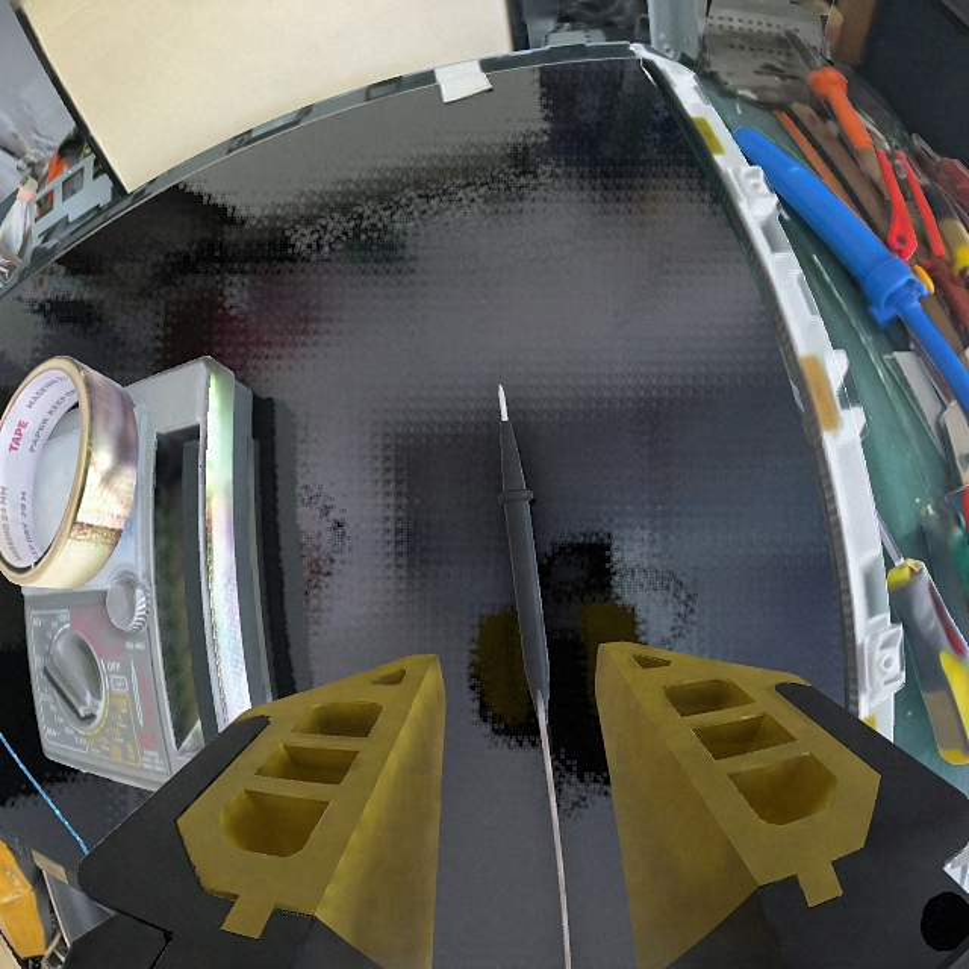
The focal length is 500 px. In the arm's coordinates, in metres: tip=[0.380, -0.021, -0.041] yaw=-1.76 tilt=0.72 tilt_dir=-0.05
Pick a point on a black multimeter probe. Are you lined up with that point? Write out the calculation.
Black multimeter probe: pixel (518, 536)
Where the gripper would land if it went straight down: (538, 653)
Offset right in the image ≈ -0.004 m
Offset up in the image ≈ 0.035 m
Image right, in the arm's axes = (cos(yaw), sin(yaw)) = (cos(-1.76), sin(-1.76)) = (-0.188, -0.982)
Image up, in the arm's axes = (-sin(yaw), cos(yaw)) = (0.982, -0.188)
Move = offset right * image right + offset up * image up = -0.004 * (-0.188, -0.982) + 0.035 * (0.982, -0.188) = (0.035, -0.003) m
New position = tip + move = (0.380, -0.021) + (0.035, -0.003) = (0.415, -0.024) m
Length of the move = sqrt(0.035^2 + (-0.003)^2) = 0.035 m
Lined up (within 0.02 m)? 0.035 >= 0.02, so no
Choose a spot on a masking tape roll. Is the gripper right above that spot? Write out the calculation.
Masking tape roll: pixel (115, 448)
Where the gripper would land if it went straight down: (538, 653)
Offset right in the image ≈ -0.136 m
Offset up in the image ≈ 0.067 m
Image right, in the arm's axes = (cos(yaw), sin(yaw)) = (cos(-1.76), sin(-1.76)) = (-0.188, -0.982)
Image up, in the arm's axes = (-sin(yaw), cos(yaw)) = (0.982, -0.188)
Move = offset right * image right + offset up * image up = -0.136 * (-0.188, -0.982) + 0.067 * (0.982, -0.188) = (0.091, 0.121) m
New position = tip + move = (0.380, -0.021) + (0.091, 0.121) = (0.471, 0.100) m
Length of the move = sqrt(0.091^2 + 0.121^2) = 0.151 m
Lined up (within 0.02 m)? 0.151 >= 0.02, so no
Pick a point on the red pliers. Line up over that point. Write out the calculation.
Red pliers: pixel (907, 244)
Where the gripper would land if it went straight down: (538, 653)
Offset right in the image ≈ 0.246 m
Offset up in the image ≈ 0.191 m
Image right, in the arm's axes = (cos(yaw), sin(yaw)) = (cos(-1.76), sin(-1.76)) = (-0.188, -0.982)
Image up, in the arm's axes = (-sin(yaw), cos(yaw)) = (0.982, -0.188)
Move = offset right * image right + offset up * image up = 0.246 * (-0.188, -0.982) + 0.191 * (0.982, -0.188) = (0.141, -0.277) m
New position = tip + move = (0.380, -0.021) + (0.141, -0.277) = (0.521, -0.298) m
Length of the move = sqrt(0.141^2 + (-0.277)^2) = 0.311 m
Lined up before the move (within 0.02 m)? 0.311 >= 0.02, so no
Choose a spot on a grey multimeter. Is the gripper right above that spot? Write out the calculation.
Grey multimeter: pixel (190, 651)
Where the gripper would land if it went straight down: (538, 653)
Offset right in the image ≈ -0.125 m
Offset up in the image ≈ -0.002 m
Image right, in the arm's axes = (cos(yaw), sin(yaw)) = (cos(-1.76), sin(-1.76)) = (-0.188, -0.982)
Image up, in the arm's axes = (-sin(yaw), cos(yaw)) = (0.982, -0.188)
Move = offset right * image right + offset up * image up = -0.125 * (-0.188, -0.982) + (-0.002) * (0.982, -0.188) = (0.022, 0.123) m
New position = tip + move = (0.380, -0.021) + (0.022, 0.123) = (0.402, 0.102) m
Length of the move = sqrt(0.022^2 + 0.123^2) = 0.125 m
Lined up (within 0.02 m)? 0.125 >= 0.02, so no
